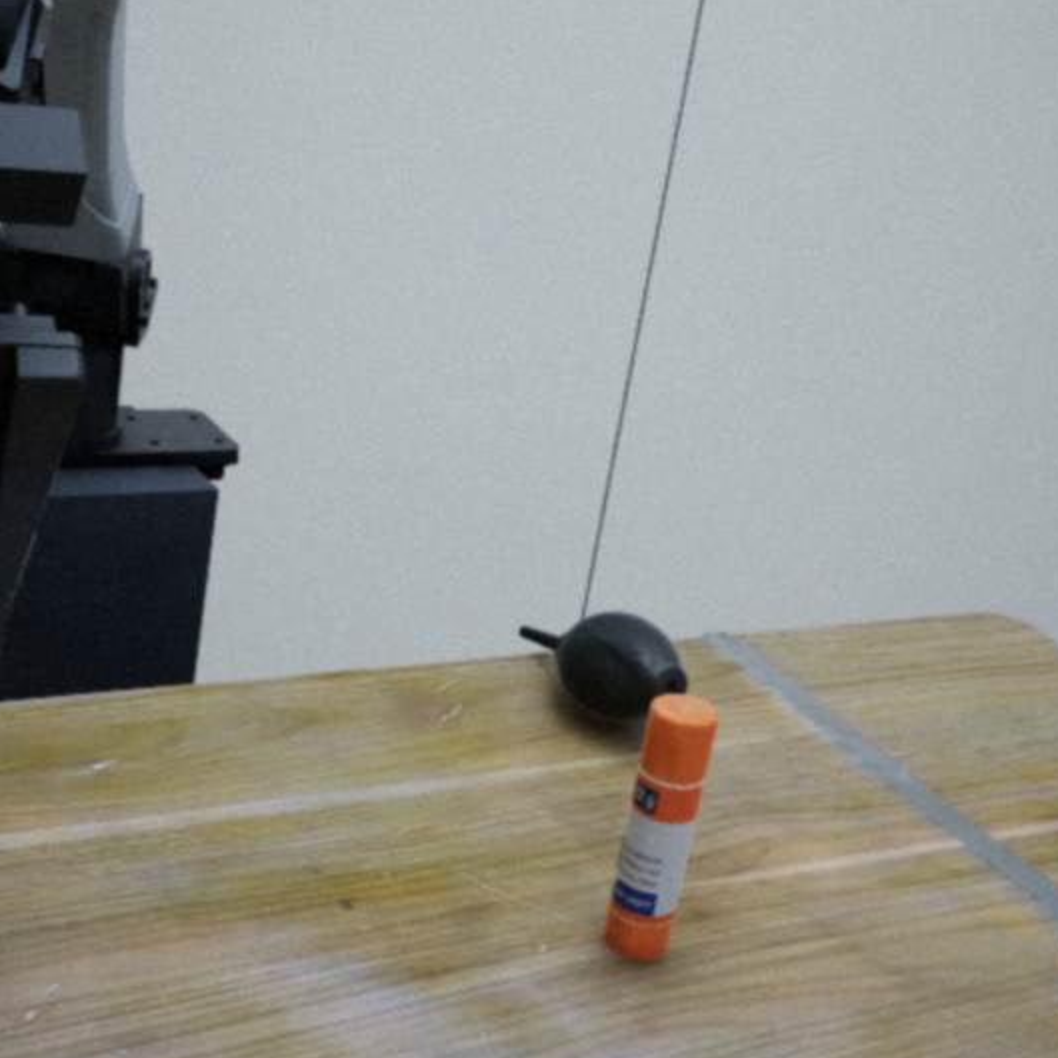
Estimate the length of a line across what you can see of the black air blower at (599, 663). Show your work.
True span ≈ 5.3 cm
Edges: (566, 690), (651, 622)
Span in pixels = sqrt((651 - 566)^2 + (690 - 622)^2) = 109 px
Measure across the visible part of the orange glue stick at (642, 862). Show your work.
True span ≈ 2.6 cm
Edges: (618, 857), (683, 871)
Span in pixels = sqrt((683 - 618)^2 + (871 - 857)^2) = 66 px
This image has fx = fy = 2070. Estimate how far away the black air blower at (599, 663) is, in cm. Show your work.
Distance from the camera = focal length * true span / span in pixels = 2070 * 5.3 / 109 = 100.7 cm
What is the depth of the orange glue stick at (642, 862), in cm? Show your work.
Distance from the camera = focal length * true span / span in pixels = 2070 * 2.6 / 66 = 81.5 cm
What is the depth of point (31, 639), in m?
1.16
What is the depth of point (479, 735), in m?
0.96
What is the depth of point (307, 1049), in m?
0.72
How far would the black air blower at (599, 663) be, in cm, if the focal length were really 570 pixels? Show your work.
Distance from the camera = focal length * true span / span in pixels = 570 * 5.3 / 109 = 27.7 cm
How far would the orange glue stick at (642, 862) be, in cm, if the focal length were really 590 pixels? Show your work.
Distance from the camera = focal length * true span / span in pixels = 590 * 2.6 / 66 = 23.2 cm
